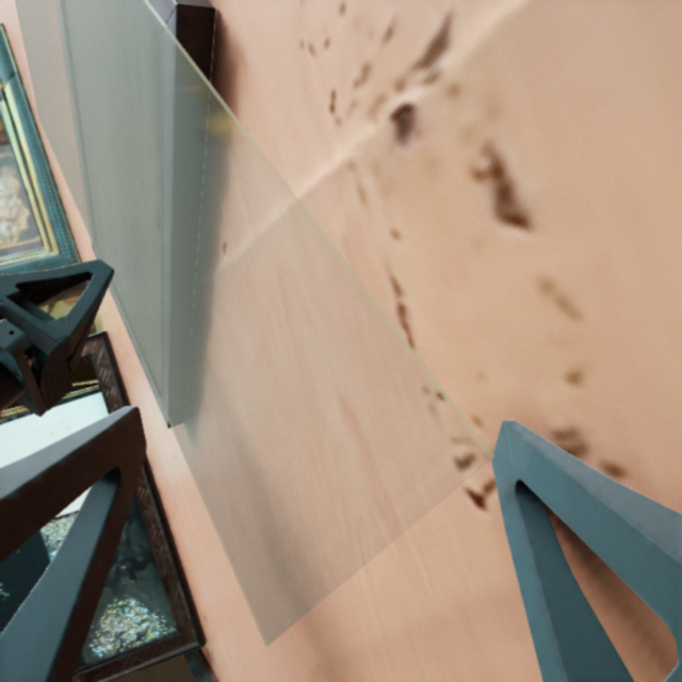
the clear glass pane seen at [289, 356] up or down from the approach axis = down
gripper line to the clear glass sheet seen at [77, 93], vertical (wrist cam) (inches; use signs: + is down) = -2.3
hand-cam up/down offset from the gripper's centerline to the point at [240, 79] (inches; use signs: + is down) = -2.9
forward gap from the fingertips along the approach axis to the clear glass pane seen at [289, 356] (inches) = 2.3
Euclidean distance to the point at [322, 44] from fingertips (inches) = 4.6
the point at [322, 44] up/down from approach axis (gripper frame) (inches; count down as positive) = -3.3
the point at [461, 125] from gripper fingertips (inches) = 3.2
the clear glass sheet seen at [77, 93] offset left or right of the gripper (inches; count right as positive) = -8.0
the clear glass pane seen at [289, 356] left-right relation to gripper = left
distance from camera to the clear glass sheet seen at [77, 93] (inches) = 14.9
